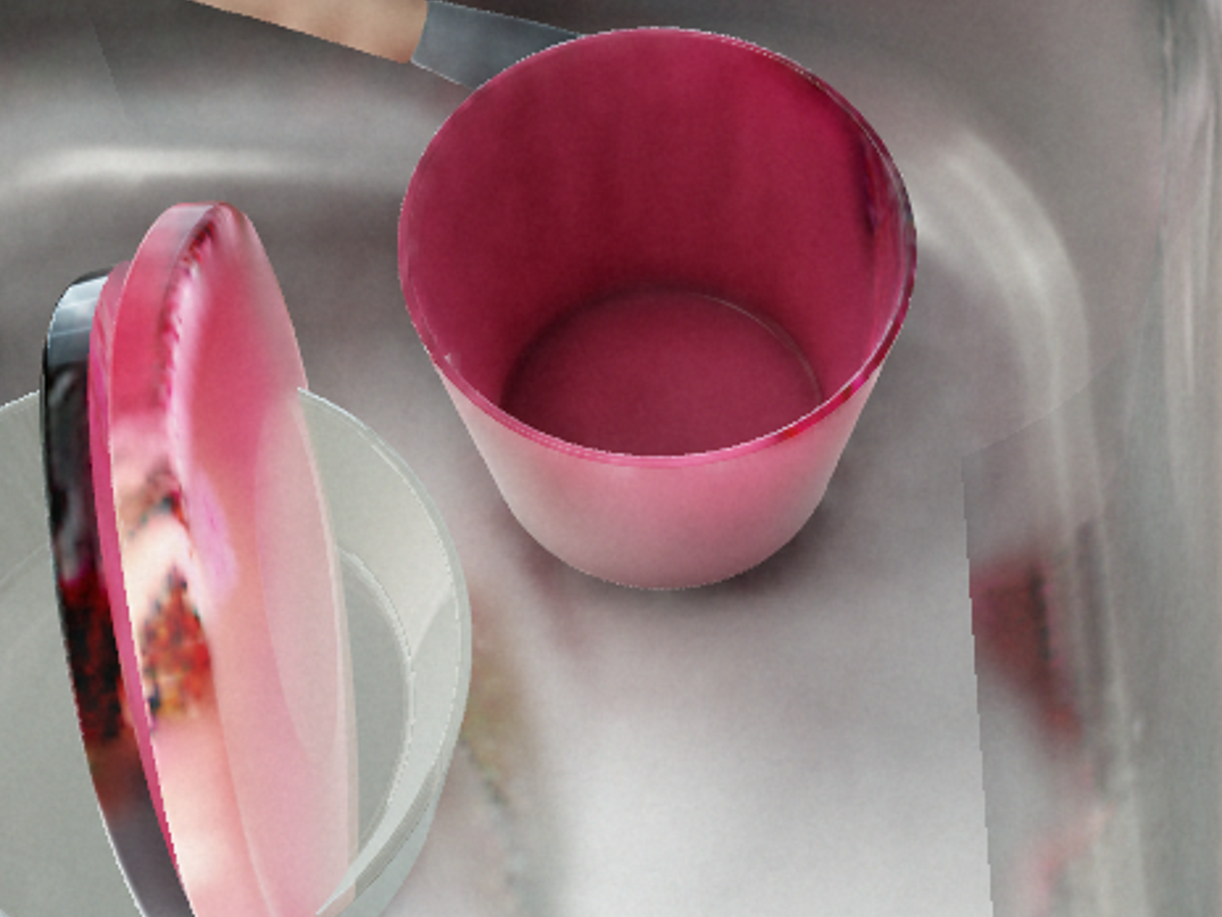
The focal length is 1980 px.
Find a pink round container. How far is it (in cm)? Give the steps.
Location: (670, 233)
Opposite edges: (555, 45), (797, 530)
Apparent span = √((797 - 555)² + (530 - 45)²) = 542 px
True span ≈ 10.3 cm
Depth = focal length × true span / apparent span = 1980 × 10.3 / 542 = 37.6 cm
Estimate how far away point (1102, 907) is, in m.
0.356
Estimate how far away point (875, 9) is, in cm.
42.1
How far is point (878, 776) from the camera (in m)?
0.376
